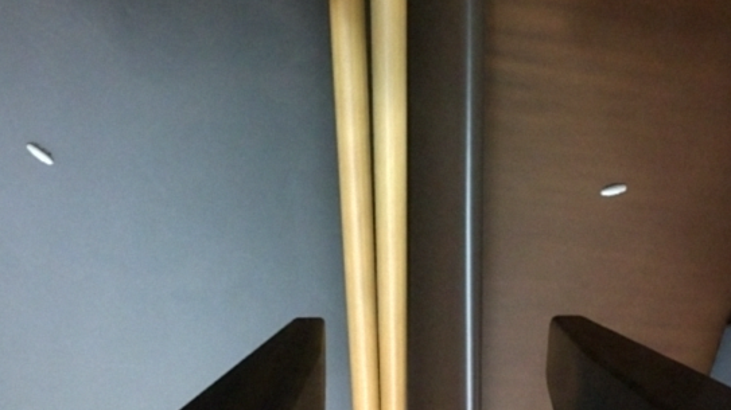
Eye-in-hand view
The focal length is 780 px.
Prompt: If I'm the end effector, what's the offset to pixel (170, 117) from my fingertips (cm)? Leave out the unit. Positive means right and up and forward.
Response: (-5.0, +1.9, +6.7)

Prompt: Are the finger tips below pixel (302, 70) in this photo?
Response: yes

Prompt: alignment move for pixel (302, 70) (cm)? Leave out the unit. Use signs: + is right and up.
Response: (-2.2, +2.9)

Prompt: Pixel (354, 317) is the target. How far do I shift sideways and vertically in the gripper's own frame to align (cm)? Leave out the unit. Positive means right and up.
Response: (-1.1, -2.7)

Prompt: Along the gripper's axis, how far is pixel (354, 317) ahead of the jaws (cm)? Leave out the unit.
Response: 6.4

